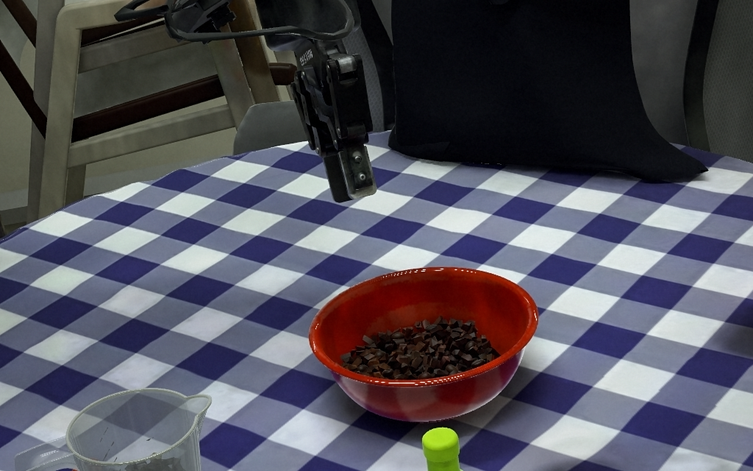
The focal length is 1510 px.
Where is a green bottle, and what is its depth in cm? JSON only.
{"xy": [445, 442], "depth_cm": 83.0}
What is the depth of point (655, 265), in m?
1.227
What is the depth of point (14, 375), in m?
1.187
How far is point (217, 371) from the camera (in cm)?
115.8
